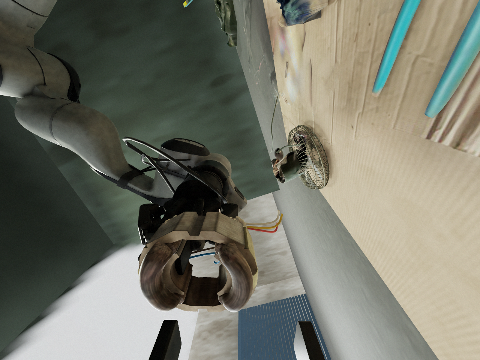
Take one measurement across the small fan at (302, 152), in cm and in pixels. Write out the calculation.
True size: about 16.3 cm
Edges: (298, 176), (308, 127)
Size in the image = sqrt((308 - 298)^2 + (176 - 127)^2) = 50 px
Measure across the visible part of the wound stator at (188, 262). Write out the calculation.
True size: about 8.7 cm
Edges: (139, 263), (256, 261)
Size in the image = sqrt((256 - 139)^2 + (263 - 261)^2) = 117 px
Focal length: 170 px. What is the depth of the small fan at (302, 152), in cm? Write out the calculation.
Distance = focal length * true size / size in the image = 170 * 16.3 / 50 = 55.4 cm
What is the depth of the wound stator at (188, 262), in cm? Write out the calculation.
Distance = focal length * true size / size in the image = 170 * 8.7 / 117 = 12.6 cm
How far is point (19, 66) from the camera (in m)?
0.333
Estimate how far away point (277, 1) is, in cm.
30.3
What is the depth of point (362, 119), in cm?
30.1
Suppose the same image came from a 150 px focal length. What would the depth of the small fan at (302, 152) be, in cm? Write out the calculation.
Distance = focal length * true size / size in the image = 150 * 16.3 / 50 = 48.9 cm
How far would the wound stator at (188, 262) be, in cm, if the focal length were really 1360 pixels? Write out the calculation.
Distance = focal length * true size / size in the image = 1360 * 8.7 / 117 = 101.1 cm
